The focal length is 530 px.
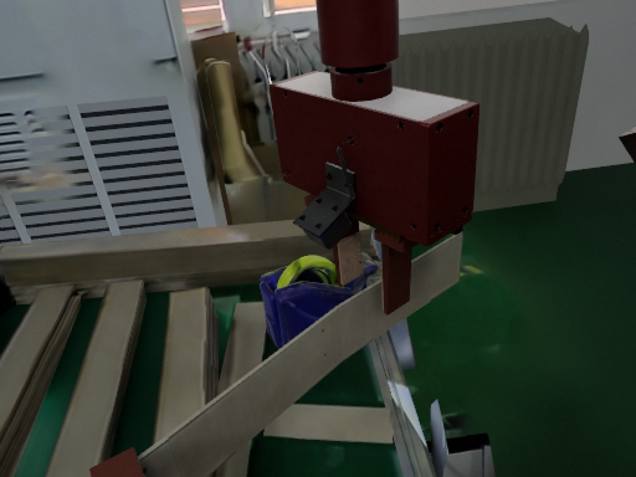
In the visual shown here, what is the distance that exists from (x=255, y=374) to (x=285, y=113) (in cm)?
17.5

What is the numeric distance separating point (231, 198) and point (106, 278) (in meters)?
1.284

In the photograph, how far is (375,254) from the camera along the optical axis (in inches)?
32.74

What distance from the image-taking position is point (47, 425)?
0.640m

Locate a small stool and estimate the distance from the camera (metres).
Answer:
(463, 441), 1.216 metres

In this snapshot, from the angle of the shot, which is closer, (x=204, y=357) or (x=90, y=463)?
(x=90, y=463)

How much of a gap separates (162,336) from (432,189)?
0.582m

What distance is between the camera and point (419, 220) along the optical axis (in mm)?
298

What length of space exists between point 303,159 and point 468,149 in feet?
0.387

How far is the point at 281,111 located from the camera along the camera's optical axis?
36.3 centimetres

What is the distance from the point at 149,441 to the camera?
0.606 m

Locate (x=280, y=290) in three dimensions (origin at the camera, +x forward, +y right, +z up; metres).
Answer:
(0.659, -0.047, -0.065)

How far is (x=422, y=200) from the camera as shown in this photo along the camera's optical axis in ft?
0.949

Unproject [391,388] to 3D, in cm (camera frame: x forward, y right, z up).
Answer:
(64.9, 9.1, -18.4)

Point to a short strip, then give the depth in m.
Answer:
[349, 419], 0.604 m

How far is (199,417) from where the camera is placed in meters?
0.309

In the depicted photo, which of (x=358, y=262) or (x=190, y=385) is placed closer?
(x=358, y=262)

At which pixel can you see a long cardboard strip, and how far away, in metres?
(219, 439), 0.328 metres

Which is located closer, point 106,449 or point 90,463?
point 90,463

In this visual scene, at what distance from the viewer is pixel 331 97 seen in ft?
1.054
